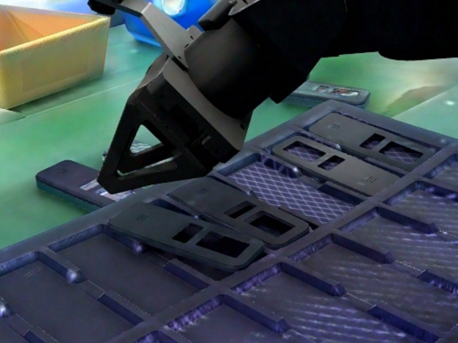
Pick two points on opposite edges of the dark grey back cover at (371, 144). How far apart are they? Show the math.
Physical size ~ 11.0 cm
Opposite edges: (314, 123), (422, 163)
Size in the image = sqrt((422 - 314)**2 + (163 - 123)**2) = 115 px
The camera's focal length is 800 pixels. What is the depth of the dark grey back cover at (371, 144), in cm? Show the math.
Distance = focal length * physical size / size in the image = 800 * 11.0 / 115 = 76.5 cm
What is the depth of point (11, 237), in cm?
69.9
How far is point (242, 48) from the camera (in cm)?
45.8
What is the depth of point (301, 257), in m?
0.58
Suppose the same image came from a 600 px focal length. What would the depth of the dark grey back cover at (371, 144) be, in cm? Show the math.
Distance = focal length * physical size / size in the image = 600 * 11.0 / 115 = 57.4 cm
